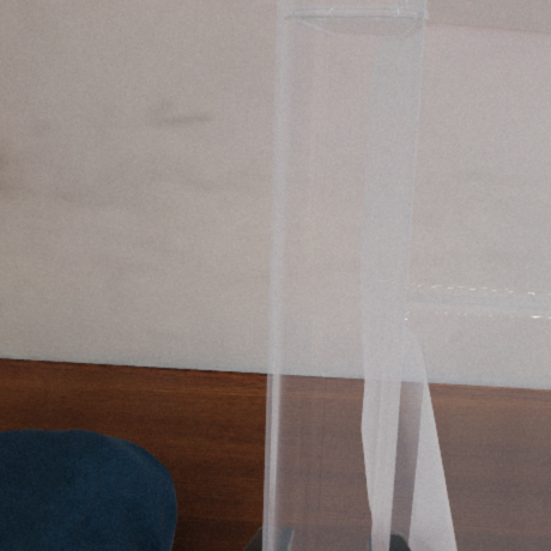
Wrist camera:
Operator: Is it the surface at (103, 204) or the surface at (86, 442) that's closer to the camera?
Robot: The surface at (86, 442)
Operator: Depth reading at the surface at (231, 89)?
Robot: ~436 millimeters
Operator: What is the distance between the camera and the surface at (246, 104)?
Robot: ~438 millimeters
Operator: Estimate the true distance between the surface at (246, 104) and the surface at (204, 56).
Robot: ~37 millimeters
Operator: What depth does the camera see the surface at (162, 103) at?
Robot: ~442 millimeters
